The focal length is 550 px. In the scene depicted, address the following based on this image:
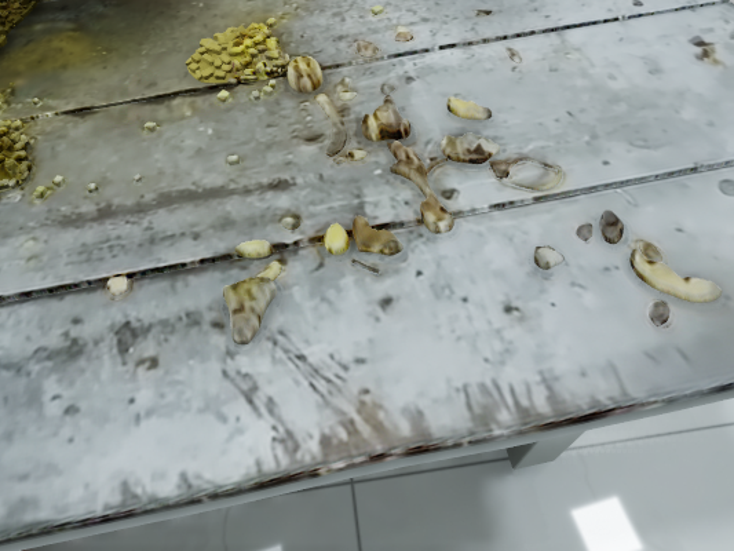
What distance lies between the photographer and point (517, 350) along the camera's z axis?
6.77 inches

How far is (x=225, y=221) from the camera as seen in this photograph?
0.203 m

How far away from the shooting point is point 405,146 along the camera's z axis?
0.720 feet

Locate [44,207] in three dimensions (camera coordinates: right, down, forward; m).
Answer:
(-0.124, -0.026, 0.210)

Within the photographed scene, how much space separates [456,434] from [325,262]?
73 mm

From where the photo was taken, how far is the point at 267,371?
0.562ft

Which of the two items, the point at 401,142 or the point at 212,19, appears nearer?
the point at 401,142

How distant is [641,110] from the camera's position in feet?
0.739

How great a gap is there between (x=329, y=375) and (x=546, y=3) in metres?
0.213

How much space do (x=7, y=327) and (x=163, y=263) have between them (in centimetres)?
5.4

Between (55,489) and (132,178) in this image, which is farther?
(132,178)

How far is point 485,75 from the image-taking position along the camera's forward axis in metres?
0.240

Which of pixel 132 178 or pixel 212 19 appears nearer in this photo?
pixel 132 178

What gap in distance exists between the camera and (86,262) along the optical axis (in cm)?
19.6

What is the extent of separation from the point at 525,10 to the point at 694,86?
8.4 cm

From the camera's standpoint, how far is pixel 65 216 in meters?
0.207

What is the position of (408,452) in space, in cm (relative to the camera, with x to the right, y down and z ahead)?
(1.2, 5.1, 15.7)
